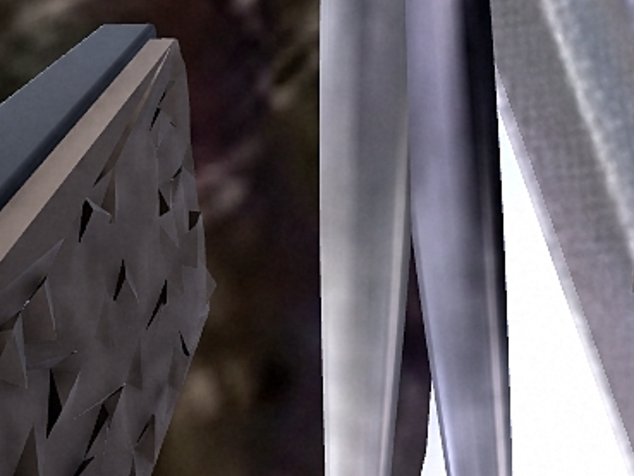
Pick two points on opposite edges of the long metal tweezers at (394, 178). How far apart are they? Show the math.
Physical span ≈ 1.6 cm
Edges: (319, 181), (501, 176)
Span in the image = √((501 − 319)² + (181 − 176)²) = 182 px
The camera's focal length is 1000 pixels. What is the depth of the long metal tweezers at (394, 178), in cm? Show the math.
Depth = focal length × physical span / span in the image = 1000 × 1.6 / 182 = 8.8 cm
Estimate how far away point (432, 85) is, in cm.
8.8
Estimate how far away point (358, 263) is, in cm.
8.8
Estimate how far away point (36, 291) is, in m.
0.046
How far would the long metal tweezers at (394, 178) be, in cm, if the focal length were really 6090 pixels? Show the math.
Depth = focal length × physical span / span in the image = 6090 × 1.6 / 182 = 53.5 cm
